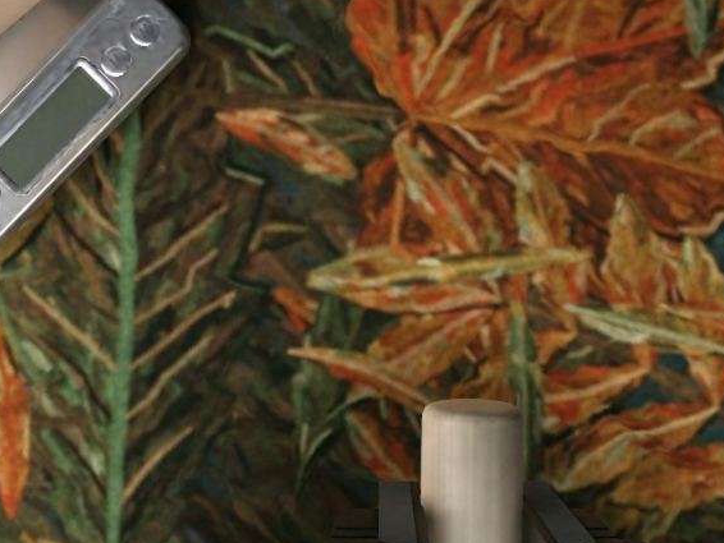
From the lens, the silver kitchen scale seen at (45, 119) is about 29.2 cm away.
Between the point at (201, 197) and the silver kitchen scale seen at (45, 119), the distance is 5.4 cm.
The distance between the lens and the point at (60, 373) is 30.4 cm.
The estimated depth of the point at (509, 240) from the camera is 30.2 cm.
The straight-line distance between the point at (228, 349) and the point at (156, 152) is 6.9 cm.
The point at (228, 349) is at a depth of 30.4 cm.
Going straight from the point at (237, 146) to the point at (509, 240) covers 9.5 cm.
